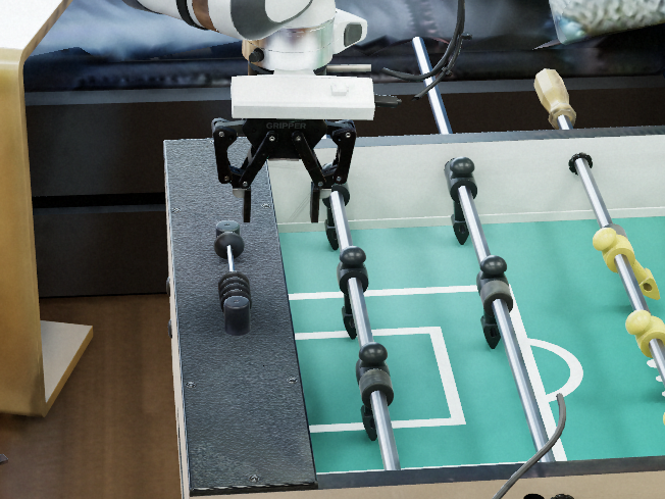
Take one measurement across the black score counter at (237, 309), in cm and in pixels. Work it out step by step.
Actual span ≈ 4.0 cm
Edges: (237, 295), (237, 335)
Span in pixels = 335 − 295 = 40 px
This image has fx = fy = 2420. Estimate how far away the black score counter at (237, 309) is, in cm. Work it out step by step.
Depth = focal length × actual span ÷ span in pixels = 2420 × 4.0 ÷ 40 = 242.0 cm
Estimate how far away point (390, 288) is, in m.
2.756
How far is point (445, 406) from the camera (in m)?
2.535
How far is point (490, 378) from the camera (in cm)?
258.6
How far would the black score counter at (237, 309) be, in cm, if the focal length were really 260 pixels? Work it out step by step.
Depth = focal length × actual span ÷ span in pixels = 260 × 4.0 ÷ 40 = 26.0 cm
